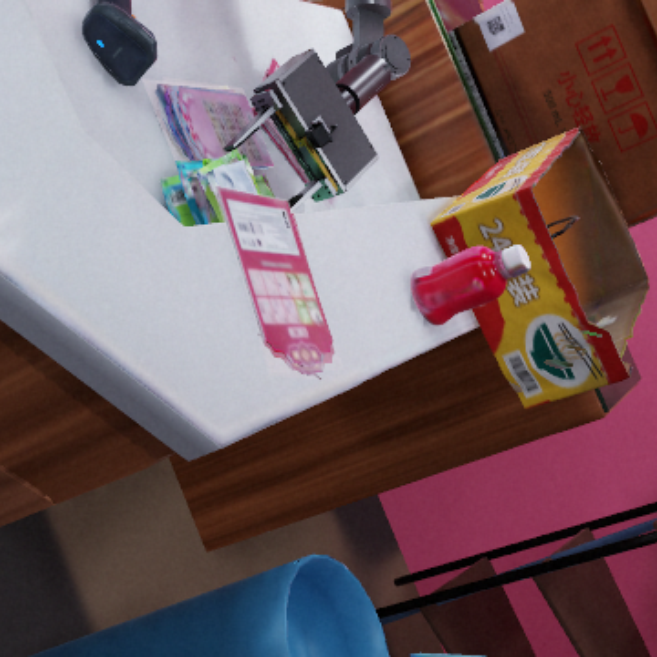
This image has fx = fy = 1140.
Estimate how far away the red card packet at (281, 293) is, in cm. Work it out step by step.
Real size ≈ 19.4 cm
Opposite edges: (248, 191), (307, 370)
Size in pixels = √((307 - 248)² + (370 - 191)²) = 188 px
Depth = focal length · real size / size in pixels = 1140 · 19.4 / 188 = 117.6 cm
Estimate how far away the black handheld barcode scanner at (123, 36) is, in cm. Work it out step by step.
Real size ≈ 6.7 cm
Opposite edges: (95, 57), (142, 24)
Size in pixels = √((142 - 95)² + (57 - 24)²) = 57 px
Depth = focal length · real size / size in pixels = 1140 · 6.7 / 57 = 134.0 cm
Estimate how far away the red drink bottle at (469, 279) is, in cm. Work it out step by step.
Real size ≈ 11.7 cm
Opposite edges: (414, 302), (504, 266)
Size in pixels = √((504 - 414)² + (302 - 266)²) = 97 px
Depth = focal length · real size / size in pixels = 1140 · 11.7 / 97 = 137.5 cm
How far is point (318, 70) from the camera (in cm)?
140.6
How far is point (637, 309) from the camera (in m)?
1.767
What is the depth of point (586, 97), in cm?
190.7
